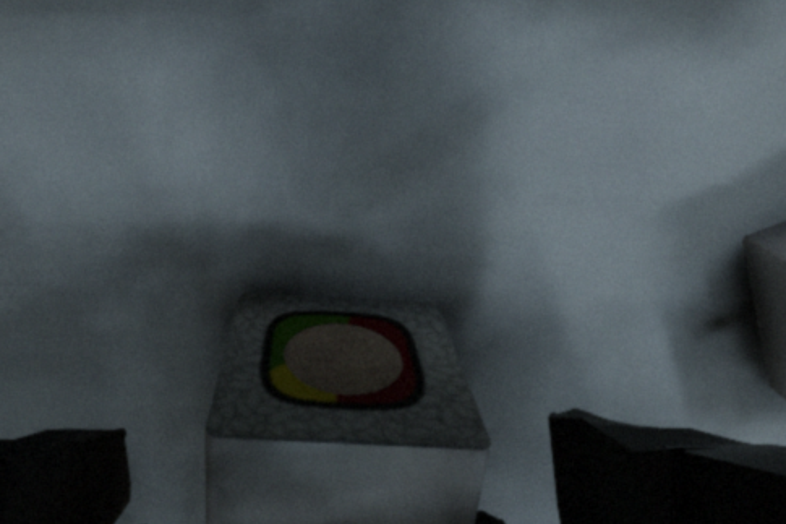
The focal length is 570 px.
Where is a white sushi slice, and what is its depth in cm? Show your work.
Pixel: (295, 456)
Edges: (206, 422), (487, 434)
Span in the image = √((487 - 206)² + (434 - 422)²) = 281 px
True span ≈ 3.7 cm
Distance from the camera = focal length × true span / span in the image = 570 × 3.7 / 281 = 7.5 cm
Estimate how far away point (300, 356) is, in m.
0.087
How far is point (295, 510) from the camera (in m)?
0.075
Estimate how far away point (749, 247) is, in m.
0.100
